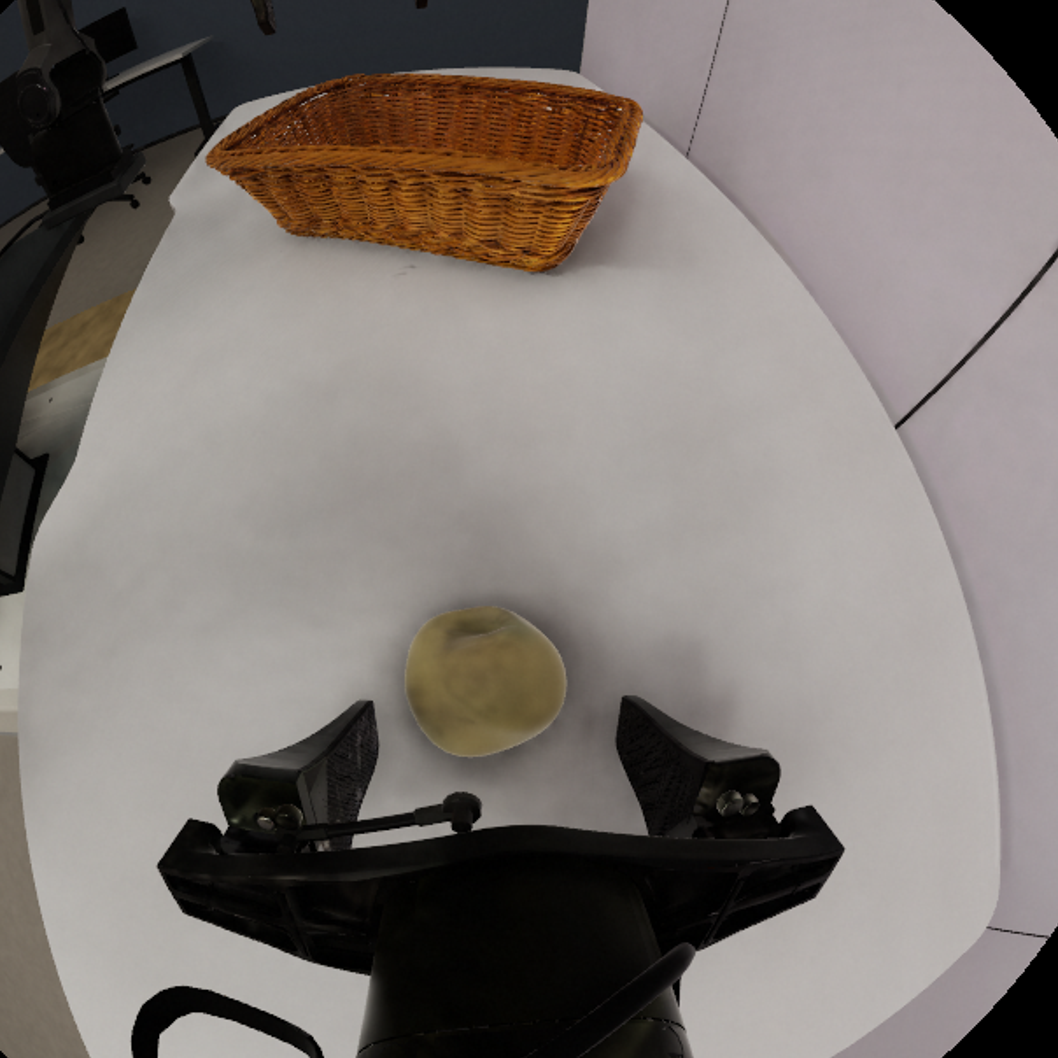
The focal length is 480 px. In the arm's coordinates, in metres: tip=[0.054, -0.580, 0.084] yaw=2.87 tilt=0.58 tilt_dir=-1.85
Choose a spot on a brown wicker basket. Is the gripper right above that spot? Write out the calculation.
Brown wicker basket: pixel (517, 174)
Spot straight below the gripper: (494, 726)
Offset right in the image ≈ 0.011 m
Offset up in the image ≈ 0.239 m
Image right, in the arm's axes = (cos(yaw), sin(yaw)) = (cos(2.87), sin(2.87)) = (-0.963, 0.268)
Image up, in the arm's axes = (-sin(yaw), cos(yaw)) = (-0.268, -0.963)
Move = offset right × image right + offset up × image up = 0.011 × (-0.963, 0.268) + 0.239 × (-0.268, -0.963) = (-0.075, -0.227) m
Target = tip + move = (0.054, -0.580) + (-0.075, -0.227) = (-0.021, -0.807) m
Distance to move = √((-0.075)² + (-0.227)²) = 0.239 m
Lined up (within 0.02 m)? 0.239 ≥ 0.02, so no
